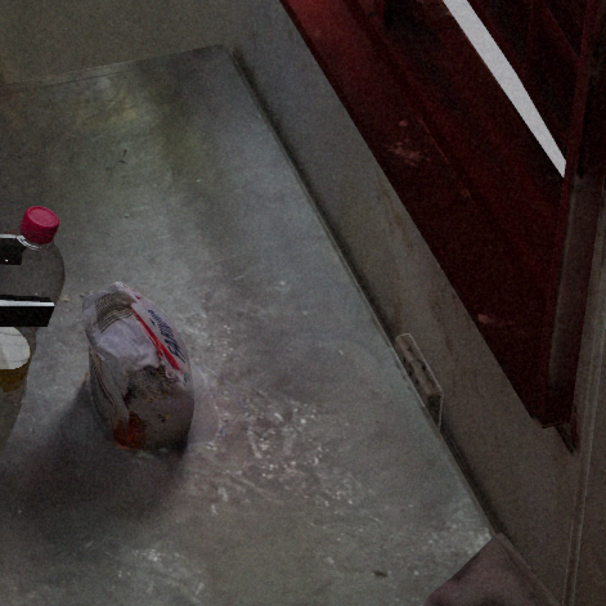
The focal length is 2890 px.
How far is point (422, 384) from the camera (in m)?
2.506
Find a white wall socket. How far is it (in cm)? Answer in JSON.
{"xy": [412, 358], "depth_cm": 252.8}
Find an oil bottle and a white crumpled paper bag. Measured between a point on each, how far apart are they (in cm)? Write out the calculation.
Oil bottle: pixel (27, 250), depth ~ 224.8 cm
White crumpled paper bag: pixel (155, 369), depth ~ 239.1 cm
Difference across the image ~ 13.6 cm
Depth difference = 239.1 - 224.8 = 14.3 cm
Distance = sqrt(difference across the image**2 + depth difference**2) = sqrt(13.6**2 + 14.3**2) = 19.7 cm
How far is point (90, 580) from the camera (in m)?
2.349
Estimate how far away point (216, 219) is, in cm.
268.3
